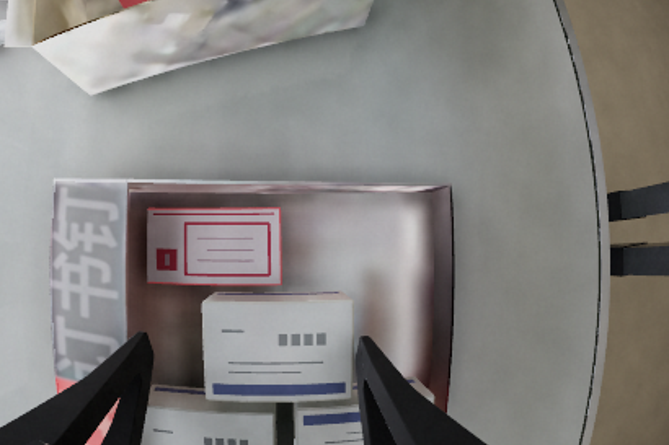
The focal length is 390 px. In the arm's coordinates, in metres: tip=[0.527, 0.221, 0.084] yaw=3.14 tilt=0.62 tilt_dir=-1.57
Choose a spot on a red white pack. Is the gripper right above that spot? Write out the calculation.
Red white pack: at (209, 240)
Spot straight below the gripper: (252, 346)
Offset right in the image ≈ -0.017 m
Offset up in the image ≈ 0.038 m
Image right, in the arm's axes = (cos(yaw), sin(yaw)) = (cos(3.14), sin(3.14)) = (-1.000, 0.002)
Image up, in the arm's axes = (-sin(yaw), cos(yaw)) = (-0.002, -1.000)
Move = offset right * image right + offset up * image up = -0.017 * (-1.000, 0.002) + 0.038 * (-0.002, -1.000) = (0.017, -0.038) m
Target = tip + move = (0.527, 0.221) + (0.017, -0.038) = (0.544, 0.183) m
Distance to move = sqrt(0.017^2 + (-0.038)^2) = 0.042 m
Lined up (within 0.02 m)? 0.042 >= 0.02, so no
